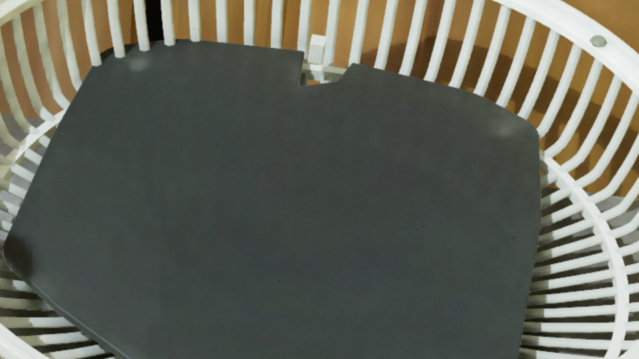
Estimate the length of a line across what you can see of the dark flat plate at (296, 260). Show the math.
Real span ≈ 16.0 cm
Opposite edges: (25, 197), (531, 281)
Span in pixels = √((531 - 25)² + (281 - 197)²) = 513 px
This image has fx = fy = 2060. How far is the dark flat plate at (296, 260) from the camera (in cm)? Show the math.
Distance = focal length · real span / span in pixels = 2060 · 16.0 / 513 = 64.2 cm
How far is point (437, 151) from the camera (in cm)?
68.8
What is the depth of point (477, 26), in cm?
71.6
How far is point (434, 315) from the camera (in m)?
0.626
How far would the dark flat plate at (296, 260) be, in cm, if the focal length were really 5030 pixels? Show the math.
Distance = focal length · real span / span in pixels = 5030 · 16.0 / 513 = 156.9 cm
